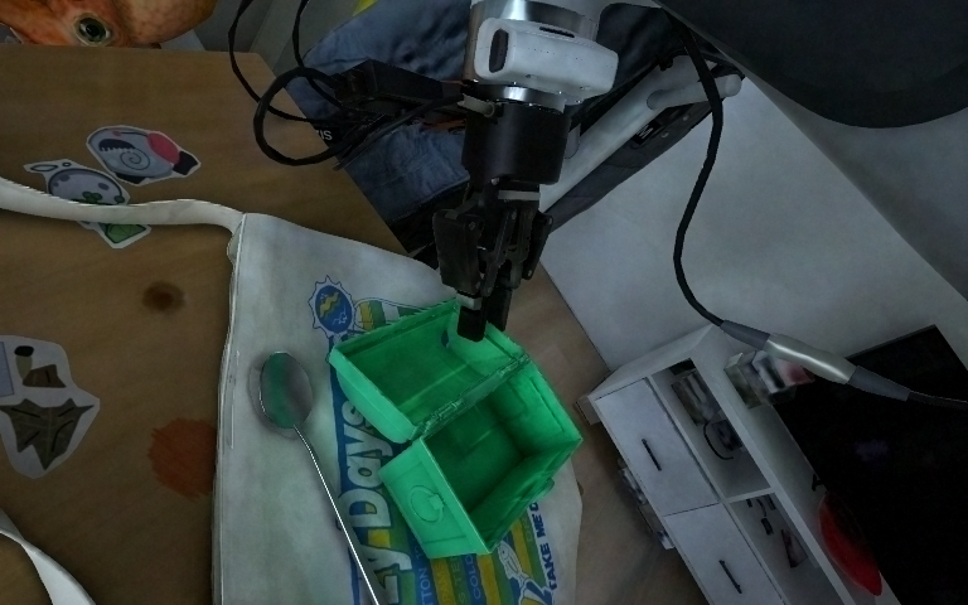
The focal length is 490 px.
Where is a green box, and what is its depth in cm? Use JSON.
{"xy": [454, 509], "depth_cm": 28.3}
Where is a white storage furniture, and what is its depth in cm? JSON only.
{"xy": [727, 545], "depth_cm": 190.2}
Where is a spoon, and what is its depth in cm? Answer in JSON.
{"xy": [279, 402], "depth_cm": 29.9}
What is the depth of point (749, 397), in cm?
187.1
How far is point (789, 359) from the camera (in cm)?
25.4
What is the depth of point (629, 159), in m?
0.628
